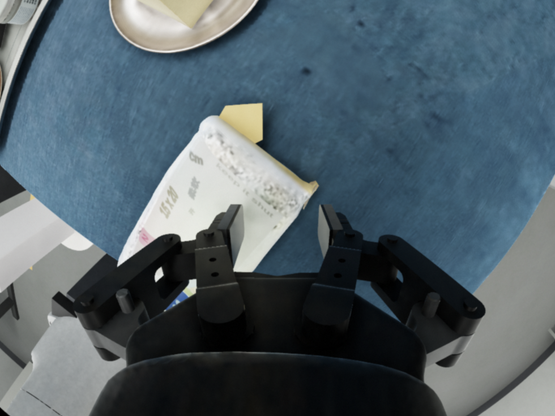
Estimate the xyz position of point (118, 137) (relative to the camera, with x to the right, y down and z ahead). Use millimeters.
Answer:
(-143, -63, 208)

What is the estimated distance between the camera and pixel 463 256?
23.8cm

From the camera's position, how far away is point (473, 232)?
22.8 centimetres

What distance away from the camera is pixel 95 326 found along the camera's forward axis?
0.07m

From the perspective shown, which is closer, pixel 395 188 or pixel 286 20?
pixel 286 20

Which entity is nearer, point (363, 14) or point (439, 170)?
point (363, 14)

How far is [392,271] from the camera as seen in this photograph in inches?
4.25

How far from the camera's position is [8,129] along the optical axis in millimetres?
202

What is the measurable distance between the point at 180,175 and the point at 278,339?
0.14 meters

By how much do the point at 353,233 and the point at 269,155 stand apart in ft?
0.30

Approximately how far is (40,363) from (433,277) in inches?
16.62

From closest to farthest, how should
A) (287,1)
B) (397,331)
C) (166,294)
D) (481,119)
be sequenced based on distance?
(397,331)
(166,294)
(287,1)
(481,119)

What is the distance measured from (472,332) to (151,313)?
0.379 feet

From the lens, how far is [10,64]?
171mm

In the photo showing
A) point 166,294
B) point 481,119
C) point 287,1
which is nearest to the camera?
point 166,294

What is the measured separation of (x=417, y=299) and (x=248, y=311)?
6.0 centimetres

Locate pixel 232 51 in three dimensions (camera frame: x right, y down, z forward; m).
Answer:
(-0.035, -0.120, 0.181)

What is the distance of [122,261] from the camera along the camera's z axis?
209 mm

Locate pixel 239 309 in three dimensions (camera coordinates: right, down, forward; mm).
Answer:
(-9, 25, 62)

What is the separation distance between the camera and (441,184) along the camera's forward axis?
212 millimetres

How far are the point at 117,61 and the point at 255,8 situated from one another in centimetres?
12.7

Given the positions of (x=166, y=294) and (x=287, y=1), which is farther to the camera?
(x=287, y=1)

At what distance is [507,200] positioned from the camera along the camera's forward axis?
8.38 inches
